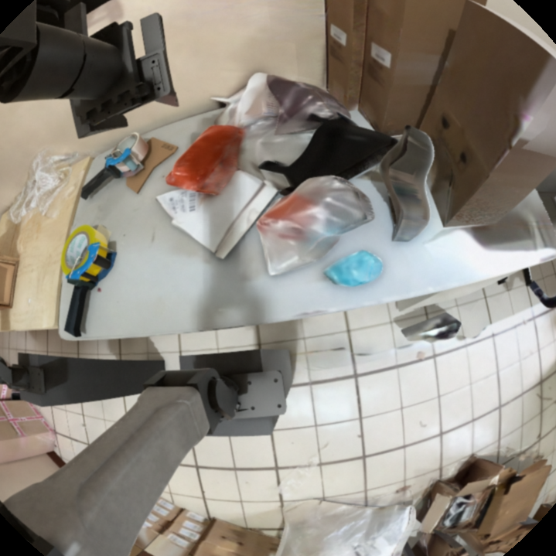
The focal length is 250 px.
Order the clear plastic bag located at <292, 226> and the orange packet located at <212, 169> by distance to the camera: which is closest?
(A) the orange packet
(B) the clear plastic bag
(B)

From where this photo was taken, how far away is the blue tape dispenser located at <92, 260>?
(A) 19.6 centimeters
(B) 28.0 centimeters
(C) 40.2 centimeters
(C)

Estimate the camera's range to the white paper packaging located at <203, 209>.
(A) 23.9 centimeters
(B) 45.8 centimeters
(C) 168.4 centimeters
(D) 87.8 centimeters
(B)

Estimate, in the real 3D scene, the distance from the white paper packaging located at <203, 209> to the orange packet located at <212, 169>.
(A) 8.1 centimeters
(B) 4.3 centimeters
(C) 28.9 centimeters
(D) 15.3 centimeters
(A)

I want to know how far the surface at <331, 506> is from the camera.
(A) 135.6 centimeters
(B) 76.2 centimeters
(B)

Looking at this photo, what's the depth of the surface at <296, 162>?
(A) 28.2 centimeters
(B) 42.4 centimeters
(B)

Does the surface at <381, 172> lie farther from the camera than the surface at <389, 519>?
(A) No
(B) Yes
(A)

